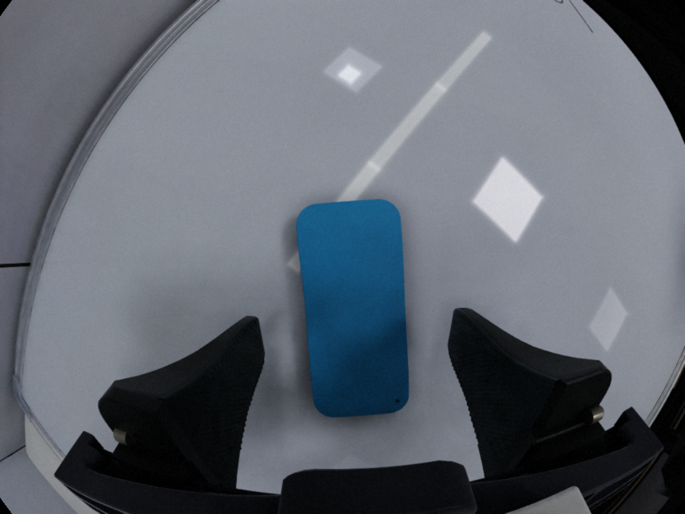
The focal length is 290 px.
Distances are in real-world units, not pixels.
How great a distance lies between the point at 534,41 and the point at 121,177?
1.042ft

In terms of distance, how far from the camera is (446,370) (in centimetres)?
15.0

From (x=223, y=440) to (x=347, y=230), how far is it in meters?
0.099

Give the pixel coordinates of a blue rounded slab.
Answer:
(362, 279)

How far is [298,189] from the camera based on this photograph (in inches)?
5.85

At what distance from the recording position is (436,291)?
0.487ft

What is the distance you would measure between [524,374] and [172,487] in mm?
94

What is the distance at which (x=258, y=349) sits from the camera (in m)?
0.113

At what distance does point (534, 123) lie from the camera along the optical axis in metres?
0.144

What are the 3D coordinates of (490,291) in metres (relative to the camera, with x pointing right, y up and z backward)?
(0.083, -0.019, -0.148)

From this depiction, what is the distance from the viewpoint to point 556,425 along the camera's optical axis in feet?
0.166

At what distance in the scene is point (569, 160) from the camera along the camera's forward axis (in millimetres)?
144

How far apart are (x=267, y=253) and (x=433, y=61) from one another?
0.153 metres

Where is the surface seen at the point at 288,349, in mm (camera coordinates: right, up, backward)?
(-30, -51, -151)

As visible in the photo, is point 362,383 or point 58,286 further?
point 58,286

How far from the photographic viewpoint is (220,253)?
0.150 m
